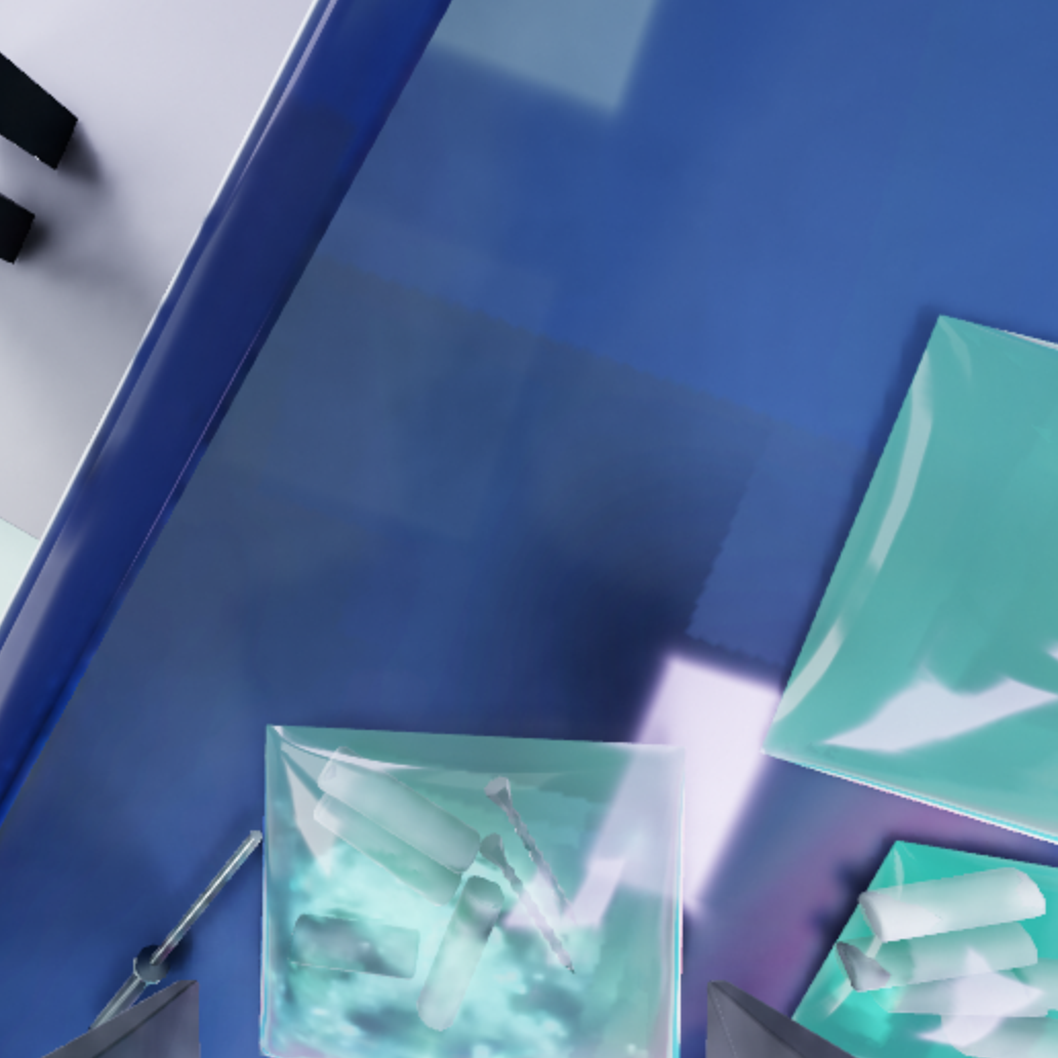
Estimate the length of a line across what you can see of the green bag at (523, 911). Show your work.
True span ≈ 6.1 cm
Edges: (262, 904), (682, 916)
Apparent span = √((682 - 262)² + (916 - 904)²) = 420 px
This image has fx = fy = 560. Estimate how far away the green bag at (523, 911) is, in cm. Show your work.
Distance from the camera = focal length × true span / apparent span = 560 × 6.1 / 420 = 8.1 cm
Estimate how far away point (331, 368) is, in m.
0.075
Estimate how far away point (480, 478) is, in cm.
7.7
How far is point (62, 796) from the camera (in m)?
0.087
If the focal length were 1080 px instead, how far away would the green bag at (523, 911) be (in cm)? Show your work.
Distance from the camera = focal length × true span / apparent span = 1080 × 6.1 / 420 = 15.7 cm
